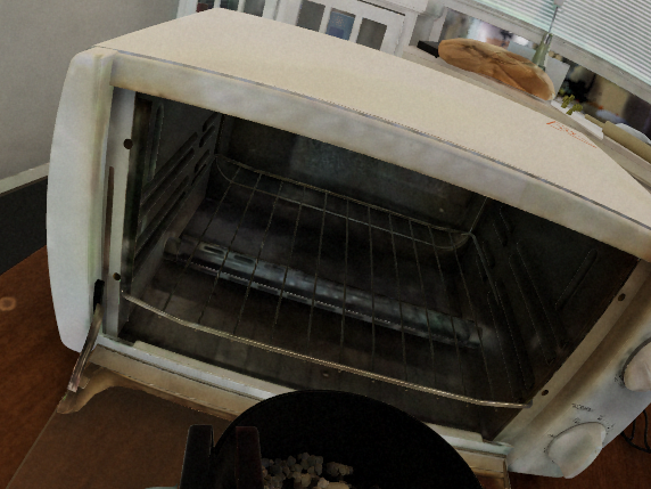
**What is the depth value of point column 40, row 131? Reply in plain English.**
Approximately 161cm.

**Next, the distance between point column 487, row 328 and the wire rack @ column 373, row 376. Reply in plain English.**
14cm or so.

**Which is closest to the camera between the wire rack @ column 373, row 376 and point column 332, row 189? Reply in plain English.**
The wire rack @ column 373, row 376 is in front.

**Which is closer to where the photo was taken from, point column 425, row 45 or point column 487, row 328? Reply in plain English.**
Going with point column 487, row 328.

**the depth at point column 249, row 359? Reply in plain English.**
The camera is 29cm from point column 249, row 359.

